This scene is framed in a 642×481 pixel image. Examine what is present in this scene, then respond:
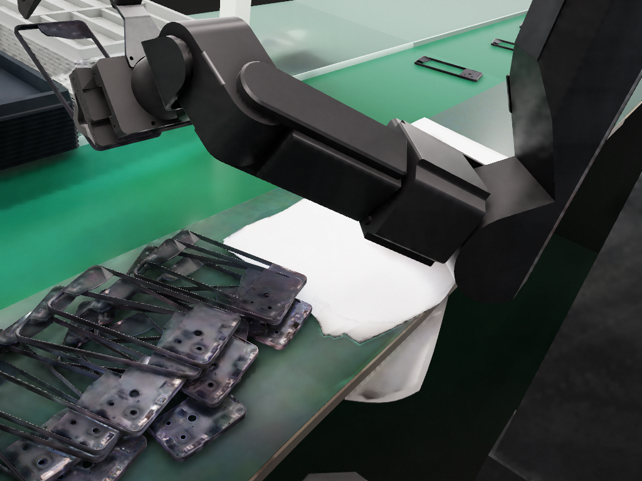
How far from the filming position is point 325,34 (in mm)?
1592

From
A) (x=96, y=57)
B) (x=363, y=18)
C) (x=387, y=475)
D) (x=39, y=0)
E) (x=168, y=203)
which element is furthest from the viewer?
(x=363, y=18)

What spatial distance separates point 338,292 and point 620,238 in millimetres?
460

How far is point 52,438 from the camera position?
459 millimetres

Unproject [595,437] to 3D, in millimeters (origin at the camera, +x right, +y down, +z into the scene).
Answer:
(139, 100, 295)

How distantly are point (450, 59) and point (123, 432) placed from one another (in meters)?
1.43

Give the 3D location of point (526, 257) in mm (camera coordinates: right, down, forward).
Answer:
(184, 15, 521)

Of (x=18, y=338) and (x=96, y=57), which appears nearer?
(x=18, y=338)

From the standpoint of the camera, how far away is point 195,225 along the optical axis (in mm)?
765

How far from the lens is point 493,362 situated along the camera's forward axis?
1687mm

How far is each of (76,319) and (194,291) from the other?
0.14 meters

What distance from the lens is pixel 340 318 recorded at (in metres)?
0.65

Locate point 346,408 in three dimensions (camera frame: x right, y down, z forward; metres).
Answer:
(0.064, 0.426, 1.474)

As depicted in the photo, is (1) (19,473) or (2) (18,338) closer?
(1) (19,473)

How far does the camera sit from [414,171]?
46.4 cm

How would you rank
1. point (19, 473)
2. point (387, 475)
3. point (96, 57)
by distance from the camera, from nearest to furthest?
point (19, 473) → point (96, 57) → point (387, 475)

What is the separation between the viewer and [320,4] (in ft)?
6.11

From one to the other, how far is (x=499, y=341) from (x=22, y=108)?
1.45m

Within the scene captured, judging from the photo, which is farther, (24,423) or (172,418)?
(172,418)

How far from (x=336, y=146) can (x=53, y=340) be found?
348 millimetres

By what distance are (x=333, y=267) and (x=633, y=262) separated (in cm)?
49.5

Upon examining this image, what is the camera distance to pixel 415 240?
1.618 feet

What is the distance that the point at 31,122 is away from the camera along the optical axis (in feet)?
2.65
